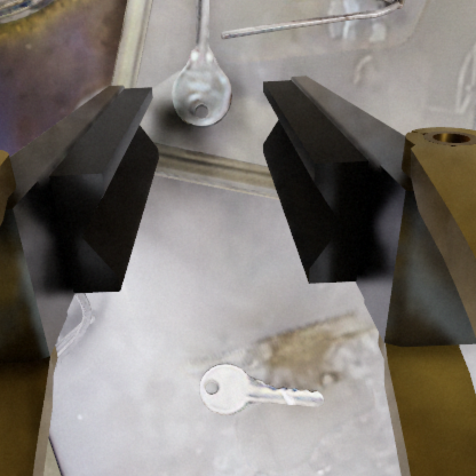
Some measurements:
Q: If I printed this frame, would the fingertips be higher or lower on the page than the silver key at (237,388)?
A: higher
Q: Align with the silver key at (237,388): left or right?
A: right
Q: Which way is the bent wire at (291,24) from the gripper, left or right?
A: right
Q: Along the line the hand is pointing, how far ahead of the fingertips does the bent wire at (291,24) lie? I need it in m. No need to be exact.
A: 0.05 m
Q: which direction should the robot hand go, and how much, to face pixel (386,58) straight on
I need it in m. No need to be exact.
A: right 0.06 m, up 0.01 m
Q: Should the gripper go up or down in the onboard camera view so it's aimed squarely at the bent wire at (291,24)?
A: up
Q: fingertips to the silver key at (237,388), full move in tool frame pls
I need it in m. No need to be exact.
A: right 0.01 m, down 0.12 m, forward 0.02 m
